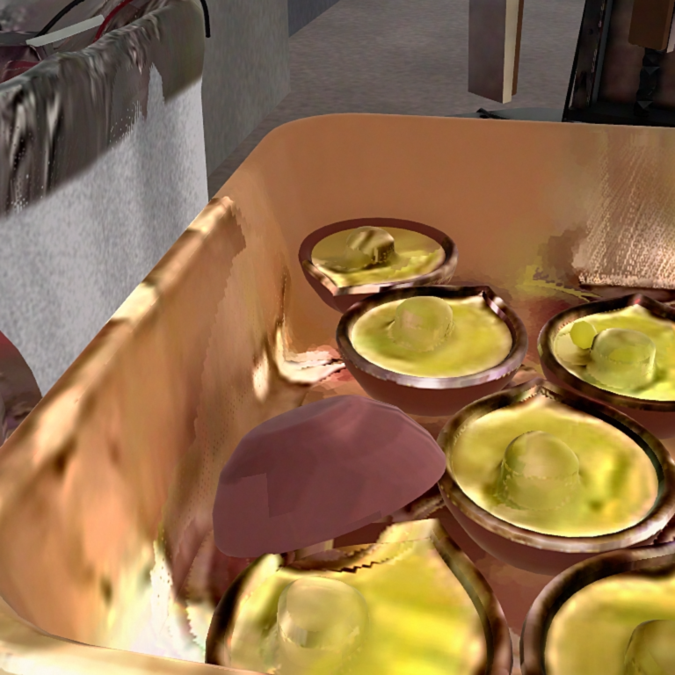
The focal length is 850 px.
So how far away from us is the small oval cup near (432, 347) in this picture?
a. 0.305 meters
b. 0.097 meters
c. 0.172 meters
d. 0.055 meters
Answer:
a
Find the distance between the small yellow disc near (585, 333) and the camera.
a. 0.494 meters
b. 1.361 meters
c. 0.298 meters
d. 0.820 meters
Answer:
c
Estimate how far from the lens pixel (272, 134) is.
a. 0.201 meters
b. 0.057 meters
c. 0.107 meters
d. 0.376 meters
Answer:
d
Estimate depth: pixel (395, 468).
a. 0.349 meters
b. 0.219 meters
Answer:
b
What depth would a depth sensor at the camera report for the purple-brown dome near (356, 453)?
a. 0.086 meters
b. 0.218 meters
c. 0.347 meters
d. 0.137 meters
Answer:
b
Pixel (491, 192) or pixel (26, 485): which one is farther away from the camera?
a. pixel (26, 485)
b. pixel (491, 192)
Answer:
b
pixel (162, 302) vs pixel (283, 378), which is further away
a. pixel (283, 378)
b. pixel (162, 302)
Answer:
a
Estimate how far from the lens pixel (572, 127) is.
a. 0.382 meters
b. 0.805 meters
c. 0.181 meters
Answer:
a
